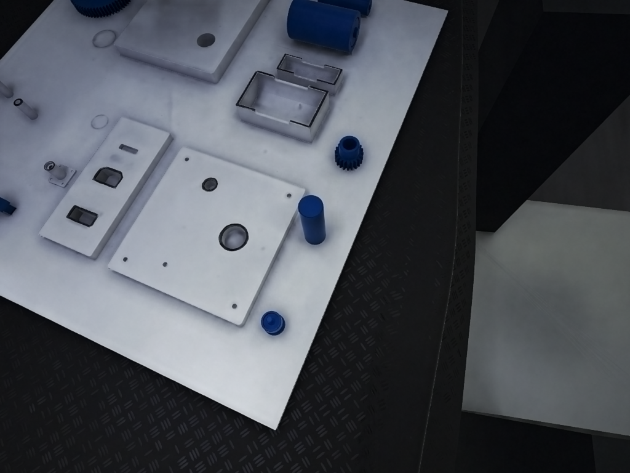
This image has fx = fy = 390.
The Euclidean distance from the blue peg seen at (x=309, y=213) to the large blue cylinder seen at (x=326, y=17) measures 19.0 centimeters.
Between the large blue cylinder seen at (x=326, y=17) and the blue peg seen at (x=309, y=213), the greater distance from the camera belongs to the large blue cylinder.
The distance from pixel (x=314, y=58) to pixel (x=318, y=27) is 2.7 centimeters.
